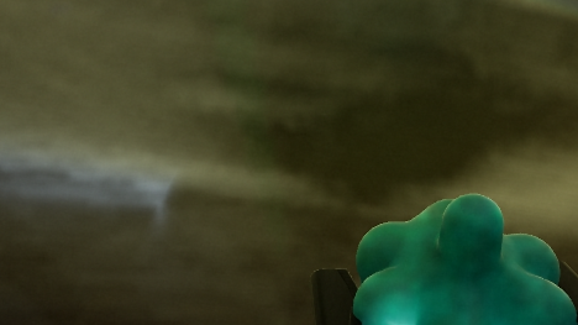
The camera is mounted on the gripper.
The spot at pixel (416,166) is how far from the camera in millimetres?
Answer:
about 191 millimetres
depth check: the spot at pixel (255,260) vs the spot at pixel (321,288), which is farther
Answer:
the spot at pixel (255,260)
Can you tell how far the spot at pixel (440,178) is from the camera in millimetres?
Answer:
about 198 millimetres
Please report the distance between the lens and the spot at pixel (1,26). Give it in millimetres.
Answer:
about 137 millimetres
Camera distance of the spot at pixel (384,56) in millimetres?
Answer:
about 149 millimetres
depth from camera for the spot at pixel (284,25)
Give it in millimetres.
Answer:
about 140 millimetres
